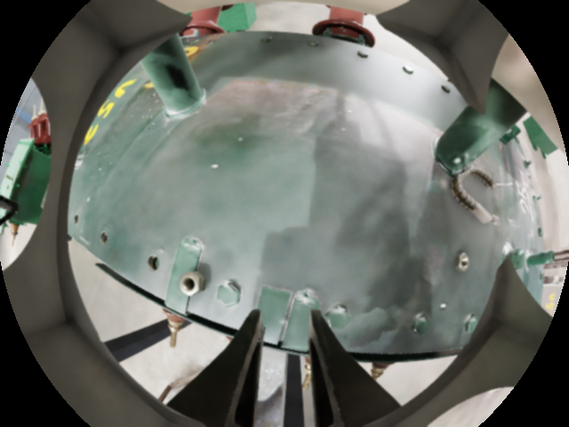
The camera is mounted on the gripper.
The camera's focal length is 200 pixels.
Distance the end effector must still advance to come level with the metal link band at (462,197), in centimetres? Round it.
7 centimetres.
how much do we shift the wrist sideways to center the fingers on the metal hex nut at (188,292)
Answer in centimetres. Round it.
7 centimetres to the left.
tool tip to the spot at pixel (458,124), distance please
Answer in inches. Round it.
8 inches.
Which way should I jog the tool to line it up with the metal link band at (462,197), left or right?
Right.
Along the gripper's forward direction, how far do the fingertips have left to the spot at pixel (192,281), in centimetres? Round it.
3 centimetres.
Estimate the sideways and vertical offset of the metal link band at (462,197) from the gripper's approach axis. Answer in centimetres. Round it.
17 centimetres to the right and 5 centimetres up.
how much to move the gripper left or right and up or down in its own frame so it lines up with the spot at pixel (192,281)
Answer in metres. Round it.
0.07 metres to the left and 0.01 metres down.
